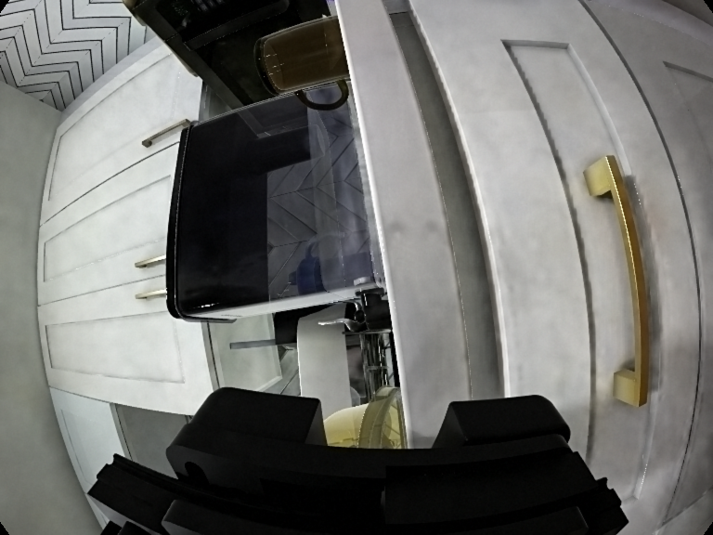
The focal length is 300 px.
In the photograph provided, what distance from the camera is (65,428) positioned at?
0.606 metres

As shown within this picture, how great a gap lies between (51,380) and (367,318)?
1.198 meters

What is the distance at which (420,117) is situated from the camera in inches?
6.24

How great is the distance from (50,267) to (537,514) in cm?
125.0

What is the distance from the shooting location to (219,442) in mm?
33

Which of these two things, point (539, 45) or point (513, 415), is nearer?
point (513, 415)

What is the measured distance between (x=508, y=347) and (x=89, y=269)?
93.0 cm

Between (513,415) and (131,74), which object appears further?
(131,74)

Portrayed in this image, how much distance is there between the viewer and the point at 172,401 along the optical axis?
0.519 metres

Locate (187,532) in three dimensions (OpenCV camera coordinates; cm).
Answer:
(-1.8, 2.9, 2.0)

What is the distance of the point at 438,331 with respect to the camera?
0.487 feet

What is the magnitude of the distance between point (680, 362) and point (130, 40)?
1424mm

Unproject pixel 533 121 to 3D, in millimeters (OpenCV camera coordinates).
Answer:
(114, -94, 155)

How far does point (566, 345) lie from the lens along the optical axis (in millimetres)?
141

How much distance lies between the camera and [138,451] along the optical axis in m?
0.607

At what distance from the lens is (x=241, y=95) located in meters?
0.596
